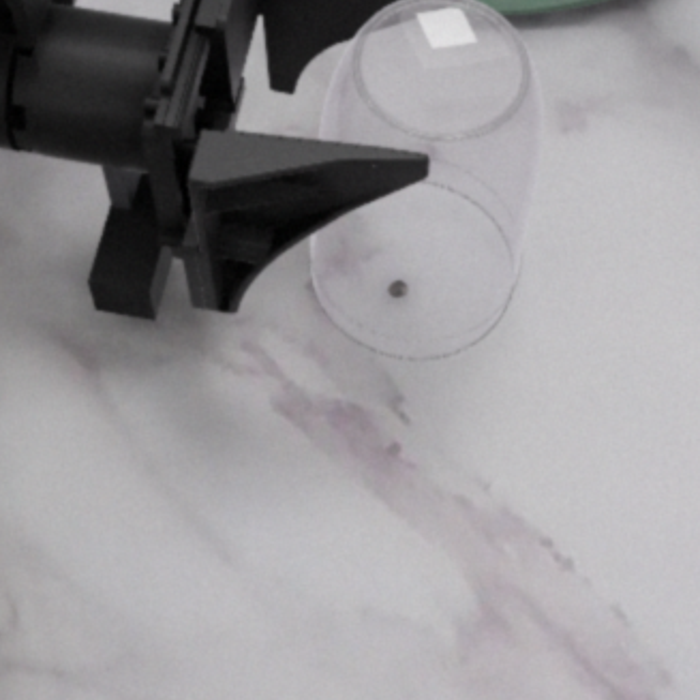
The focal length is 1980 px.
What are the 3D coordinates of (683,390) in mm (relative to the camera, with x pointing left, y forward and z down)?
(-134, 792, 16)

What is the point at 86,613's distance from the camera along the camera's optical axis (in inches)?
30.18

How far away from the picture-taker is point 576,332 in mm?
808

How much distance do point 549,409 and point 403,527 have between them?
76mm

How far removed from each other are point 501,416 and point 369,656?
0.366ft

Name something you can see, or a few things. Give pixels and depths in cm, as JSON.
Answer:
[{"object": "transparent cup", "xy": [474, 90], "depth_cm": 67.3}]

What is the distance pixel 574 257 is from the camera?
0.824 m

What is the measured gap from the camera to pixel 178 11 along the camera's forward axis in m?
0.699

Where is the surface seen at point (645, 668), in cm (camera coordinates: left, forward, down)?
(-11.0, 73.9, 11.8)

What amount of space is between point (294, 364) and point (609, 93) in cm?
18.8

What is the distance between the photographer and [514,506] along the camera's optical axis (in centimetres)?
77.4

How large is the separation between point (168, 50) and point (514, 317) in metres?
0.202

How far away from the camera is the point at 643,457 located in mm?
780

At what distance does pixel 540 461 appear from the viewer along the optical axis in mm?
782

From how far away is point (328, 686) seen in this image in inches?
29.36
